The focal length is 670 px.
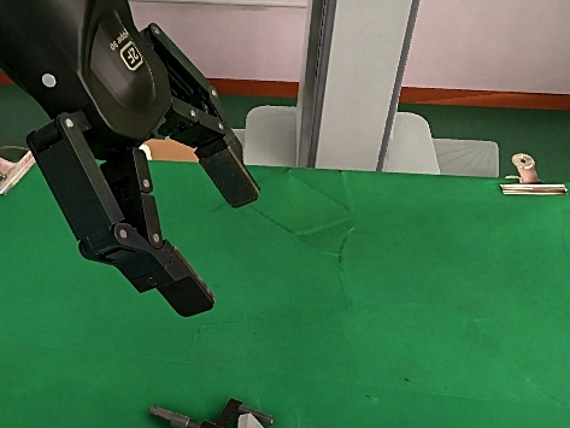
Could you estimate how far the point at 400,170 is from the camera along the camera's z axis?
167.6cm

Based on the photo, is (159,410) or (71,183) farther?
(159,410)

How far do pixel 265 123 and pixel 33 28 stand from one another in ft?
4.96

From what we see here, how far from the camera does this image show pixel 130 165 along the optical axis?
308 millimetres

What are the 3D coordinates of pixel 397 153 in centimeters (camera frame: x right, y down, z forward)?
(28.2, -15.2, 172.2)

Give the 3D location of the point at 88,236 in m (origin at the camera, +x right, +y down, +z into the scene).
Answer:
(-0.086, 0.010, 0.286)

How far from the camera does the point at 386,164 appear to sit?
163.6 cm

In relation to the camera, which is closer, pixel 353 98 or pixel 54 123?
pixel 54 123

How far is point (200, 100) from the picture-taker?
0.40 meters

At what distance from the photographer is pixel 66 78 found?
11.30 inches

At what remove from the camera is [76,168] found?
0.905 ft

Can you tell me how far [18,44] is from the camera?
280 millimetres

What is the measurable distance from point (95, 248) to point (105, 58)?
87mm

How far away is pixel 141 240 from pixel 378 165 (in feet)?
4.39

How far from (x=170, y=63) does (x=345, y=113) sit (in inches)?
44.37

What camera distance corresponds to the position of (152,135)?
32.6 cm

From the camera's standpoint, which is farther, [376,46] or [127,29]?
[376,46]
